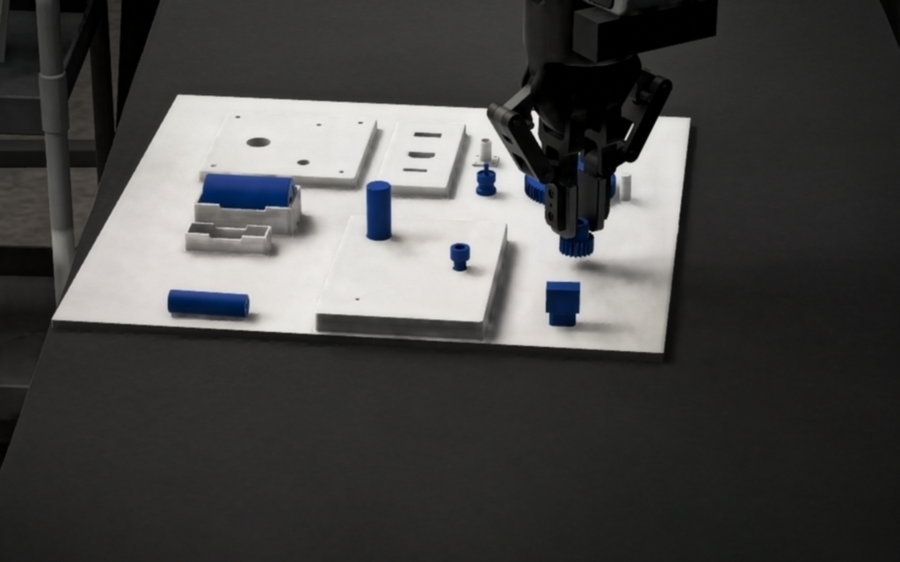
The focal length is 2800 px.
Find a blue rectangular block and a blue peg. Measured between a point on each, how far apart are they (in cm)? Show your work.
Blue rectangular block: at (562, 304), depth ≈ 174.0 cm
Blue peg: at (377, 212), depth ≈ 182.4 cm
Offset across the image ≈ 13.1 cm
Depth offset = 182.4 - 174.0 = 8.4 cm
Total distance = √(offset across the image² + depth offset²) = √(13.1² + 8.4²) = 15.6 cm
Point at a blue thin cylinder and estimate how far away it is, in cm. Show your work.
Location: (214, 304)
Edges: (167, 300), (249, 306)
Size in pixels = √((249 - 167)² + (306 - 300)²) = 82 px
Real size ≈ 5.1 cm
Distance from the camera = focal length × real size / size in pixels = 2800 × 5.1 / 82 = 174.1 cm
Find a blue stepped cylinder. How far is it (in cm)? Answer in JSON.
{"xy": [486, 188], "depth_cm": 192.9}
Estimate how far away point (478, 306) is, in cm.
174.3
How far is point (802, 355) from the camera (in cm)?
172.8
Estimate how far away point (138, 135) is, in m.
2.045
